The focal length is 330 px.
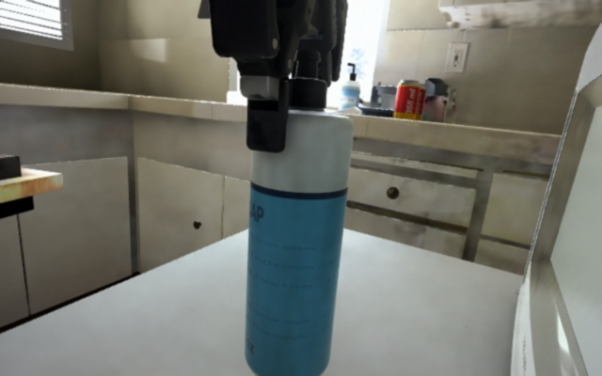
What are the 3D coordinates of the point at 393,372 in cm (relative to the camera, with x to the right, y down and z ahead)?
(8.2, 16.3, 29.3)

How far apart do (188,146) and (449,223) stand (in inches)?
40.97

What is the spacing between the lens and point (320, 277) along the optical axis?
20.0 centimetres

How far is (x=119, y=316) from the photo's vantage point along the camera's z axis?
1.098 feet

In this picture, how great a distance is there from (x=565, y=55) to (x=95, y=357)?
1490 mm

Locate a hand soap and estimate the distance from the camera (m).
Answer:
(351, 94), 1.180 m

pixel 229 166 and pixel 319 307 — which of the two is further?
pixel 229 166

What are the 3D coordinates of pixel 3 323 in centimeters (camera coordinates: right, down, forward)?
(-112.9, 51.5, 125.9)

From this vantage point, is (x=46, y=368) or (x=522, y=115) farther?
(x=522, y=115)

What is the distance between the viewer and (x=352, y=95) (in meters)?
1.181

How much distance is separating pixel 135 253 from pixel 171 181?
1.695 ft

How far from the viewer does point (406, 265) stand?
0.507 meters

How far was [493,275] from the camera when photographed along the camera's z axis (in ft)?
1.633

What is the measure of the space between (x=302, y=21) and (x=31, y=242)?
1.564 metres

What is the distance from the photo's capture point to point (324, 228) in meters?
0.193

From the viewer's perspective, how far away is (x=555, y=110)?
1165mm

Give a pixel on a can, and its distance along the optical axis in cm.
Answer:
(410, 101), 98.3 cm

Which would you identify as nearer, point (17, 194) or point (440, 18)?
point (17, 194)

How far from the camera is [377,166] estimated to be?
99.7 cm

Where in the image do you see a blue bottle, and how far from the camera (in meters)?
(310, 187), 0.184 meters
